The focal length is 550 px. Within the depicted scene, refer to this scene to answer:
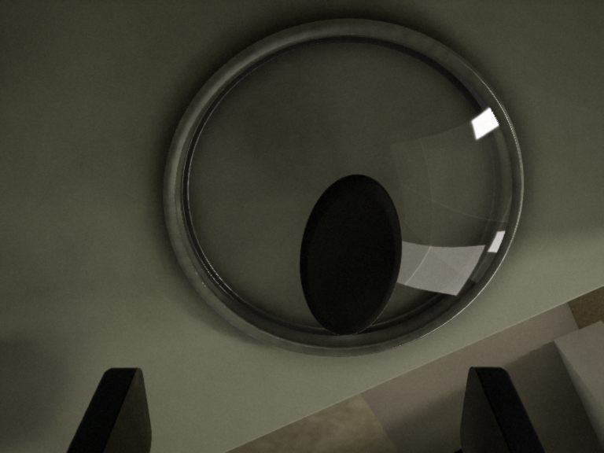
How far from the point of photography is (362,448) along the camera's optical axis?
1.515 metres

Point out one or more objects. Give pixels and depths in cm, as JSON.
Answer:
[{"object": "glass lid", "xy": [379, 226], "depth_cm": 18.6}]

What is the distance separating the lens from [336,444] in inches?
59.41

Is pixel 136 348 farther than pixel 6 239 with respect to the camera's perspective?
Yes

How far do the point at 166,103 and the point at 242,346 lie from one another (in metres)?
0.122

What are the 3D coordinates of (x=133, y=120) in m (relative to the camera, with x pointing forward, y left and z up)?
(0.228, 0.070, 0.044)

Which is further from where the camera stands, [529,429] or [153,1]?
[153,1]

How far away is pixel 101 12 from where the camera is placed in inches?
8.32

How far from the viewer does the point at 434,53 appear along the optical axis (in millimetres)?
207

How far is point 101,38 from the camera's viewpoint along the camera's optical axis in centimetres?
21.5

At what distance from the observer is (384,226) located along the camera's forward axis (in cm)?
18.6

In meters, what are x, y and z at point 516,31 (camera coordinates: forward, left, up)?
(0.215, -0.083, 0.076)

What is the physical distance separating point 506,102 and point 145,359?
0.675 ft

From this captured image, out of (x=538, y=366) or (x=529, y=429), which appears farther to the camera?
(x=538, y=366)

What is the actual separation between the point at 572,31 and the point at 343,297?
0.137 metres

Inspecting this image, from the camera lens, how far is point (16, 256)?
253 millimetres

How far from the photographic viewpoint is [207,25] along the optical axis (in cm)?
21.3

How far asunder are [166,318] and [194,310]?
1.5cm
